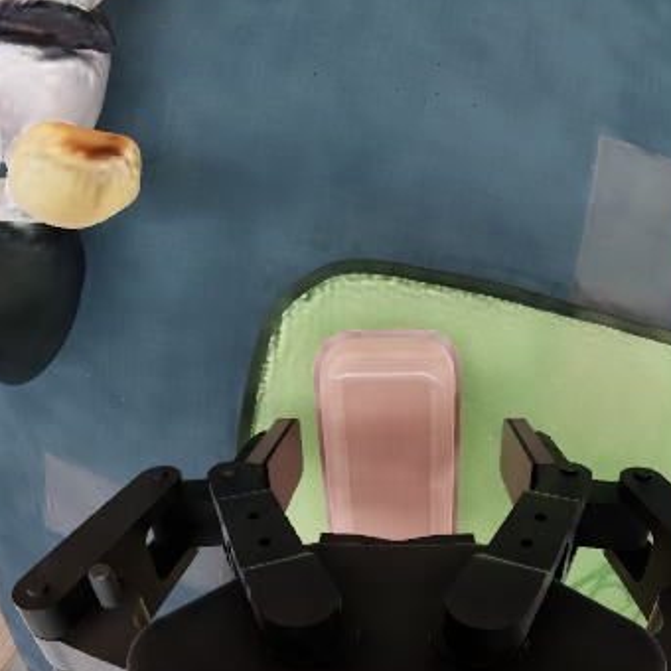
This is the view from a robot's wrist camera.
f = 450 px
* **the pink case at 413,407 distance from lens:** 0.137 m
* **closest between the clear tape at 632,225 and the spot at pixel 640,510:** the spot at pixel 640,510
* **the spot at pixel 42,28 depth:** 0.108 m
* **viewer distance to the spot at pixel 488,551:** 0.065 m
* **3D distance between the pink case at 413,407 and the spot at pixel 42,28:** 0.185 m
